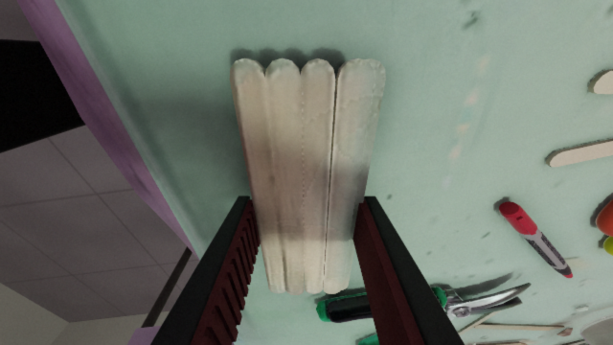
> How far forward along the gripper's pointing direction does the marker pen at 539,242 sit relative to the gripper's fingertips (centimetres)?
2.2
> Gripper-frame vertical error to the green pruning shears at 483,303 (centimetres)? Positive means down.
11.8
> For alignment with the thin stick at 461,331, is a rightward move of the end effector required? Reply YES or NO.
YES.
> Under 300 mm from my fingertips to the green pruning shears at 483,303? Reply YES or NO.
YES.
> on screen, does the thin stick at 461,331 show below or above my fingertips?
Below.
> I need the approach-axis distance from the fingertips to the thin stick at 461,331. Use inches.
1.2
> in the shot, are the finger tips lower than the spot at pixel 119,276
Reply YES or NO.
NO.
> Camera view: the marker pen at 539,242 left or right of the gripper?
right
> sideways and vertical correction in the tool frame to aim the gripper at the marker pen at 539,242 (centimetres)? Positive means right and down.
(15.2, 4.3)
